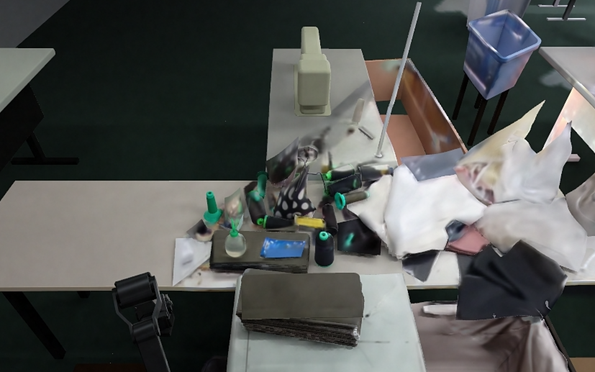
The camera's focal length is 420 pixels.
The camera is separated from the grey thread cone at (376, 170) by 1.67 metres.
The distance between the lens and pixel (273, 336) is 1.15 metres.
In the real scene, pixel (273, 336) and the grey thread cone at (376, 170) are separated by 0.80 metres, point to point.
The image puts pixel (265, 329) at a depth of 1.15 metres.
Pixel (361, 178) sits 1.67 metres from the camera.
